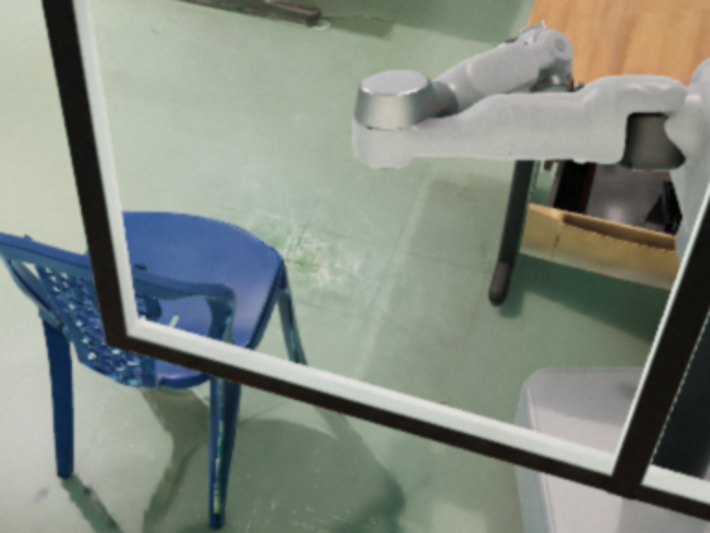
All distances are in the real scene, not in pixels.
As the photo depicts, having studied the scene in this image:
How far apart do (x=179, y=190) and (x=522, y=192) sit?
87.7 cm

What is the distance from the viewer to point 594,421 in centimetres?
244.4

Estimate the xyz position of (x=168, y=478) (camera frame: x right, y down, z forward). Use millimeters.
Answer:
(-384, 437, 2613)

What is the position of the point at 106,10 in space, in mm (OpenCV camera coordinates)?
(-711, -734, 3578)

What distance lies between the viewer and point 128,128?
3.271 m

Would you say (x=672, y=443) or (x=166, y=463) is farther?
(x=166, y=463)

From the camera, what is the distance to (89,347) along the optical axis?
87.20 inches

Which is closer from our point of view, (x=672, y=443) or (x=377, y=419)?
(x=377, y=419)

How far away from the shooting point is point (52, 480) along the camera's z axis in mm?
2598

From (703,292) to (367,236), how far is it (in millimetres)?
1757

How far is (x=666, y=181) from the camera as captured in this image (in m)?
2.533

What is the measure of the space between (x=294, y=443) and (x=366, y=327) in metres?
0.346

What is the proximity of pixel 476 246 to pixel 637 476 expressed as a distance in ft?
4.838

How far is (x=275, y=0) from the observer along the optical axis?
11.594ft

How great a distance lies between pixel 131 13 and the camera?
357.1 centimetres

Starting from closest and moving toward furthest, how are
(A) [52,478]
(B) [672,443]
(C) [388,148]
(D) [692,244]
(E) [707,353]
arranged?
(D) [692,244] → (C) [388,148] → (E) [707,353] → (B) [672,443] → (A) [52,478]

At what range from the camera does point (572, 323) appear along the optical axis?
291.2 cm

